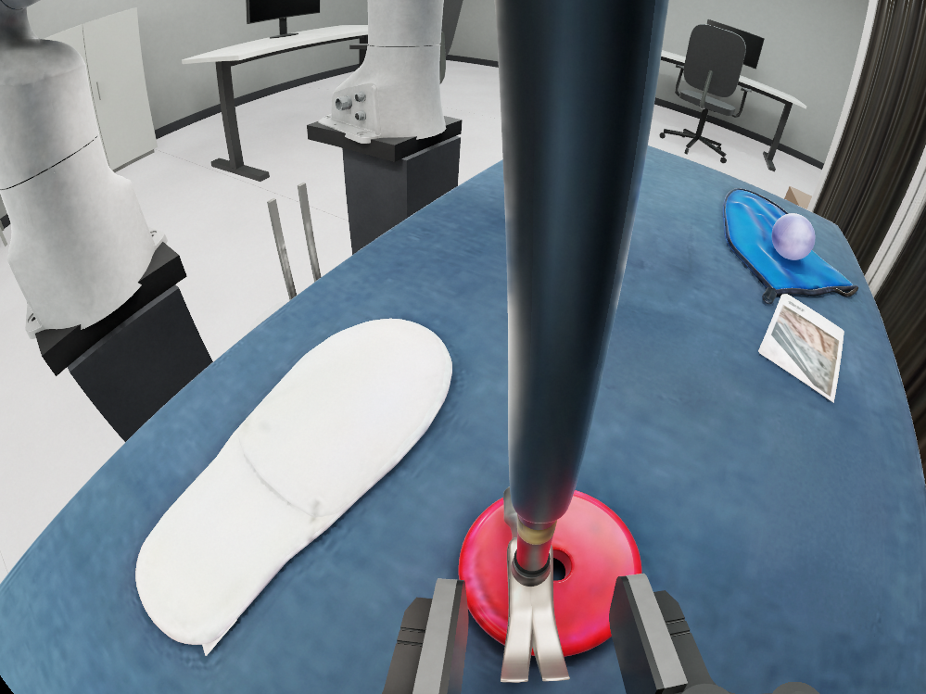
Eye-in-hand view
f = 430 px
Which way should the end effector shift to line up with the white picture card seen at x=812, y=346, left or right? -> Right, I think.
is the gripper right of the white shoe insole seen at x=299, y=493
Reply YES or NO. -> YES
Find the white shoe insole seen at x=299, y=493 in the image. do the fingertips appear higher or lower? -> In the image, the fingertips appear lower than the white shoe insole seen at x=299, y=493.
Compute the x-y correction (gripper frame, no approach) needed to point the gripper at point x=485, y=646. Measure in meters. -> The in-plane displacement from the gripper axis to point x=485, y=646 amounts to 0.020 meters left and 0.099 meters down.
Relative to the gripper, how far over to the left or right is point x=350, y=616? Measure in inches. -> Around 3.4 inches left.
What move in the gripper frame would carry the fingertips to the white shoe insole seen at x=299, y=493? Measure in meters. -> Move 0.122 meters left, 0.043 meters down and 0.104 meters forward.
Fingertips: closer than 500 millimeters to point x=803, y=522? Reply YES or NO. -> YES
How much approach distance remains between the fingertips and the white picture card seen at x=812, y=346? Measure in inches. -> It's 10.9 inches.
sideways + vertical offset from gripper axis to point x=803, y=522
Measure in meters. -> In the gripper's frame, pointing the fingers straight at point x=803, y=522 calls for a shift of 0.194 meters right and 0.092 meters down.
